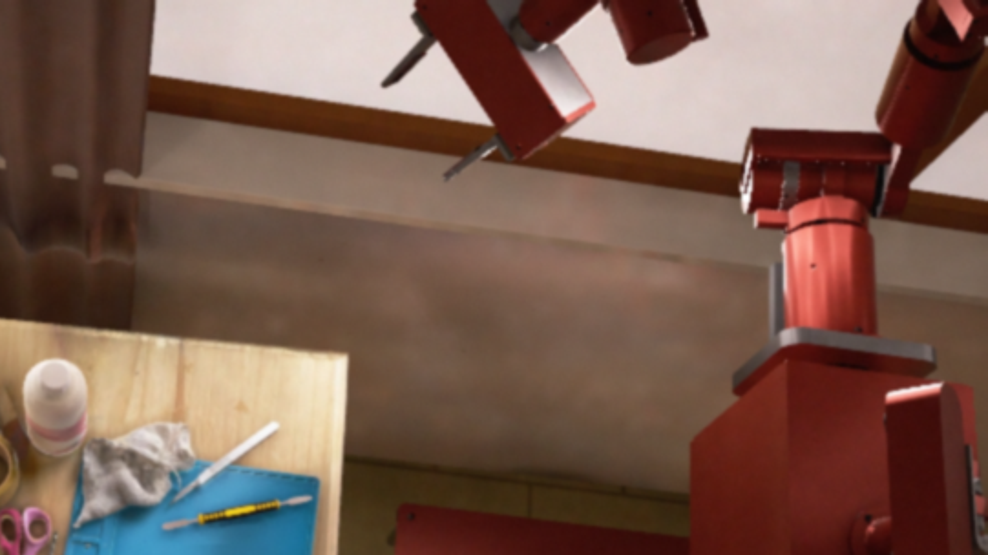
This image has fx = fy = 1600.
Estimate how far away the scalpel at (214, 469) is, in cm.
166.0
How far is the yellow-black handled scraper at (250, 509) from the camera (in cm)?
160.0
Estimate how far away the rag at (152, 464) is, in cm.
157.3
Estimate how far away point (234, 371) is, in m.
1.665
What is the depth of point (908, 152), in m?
1.422
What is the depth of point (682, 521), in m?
2.604
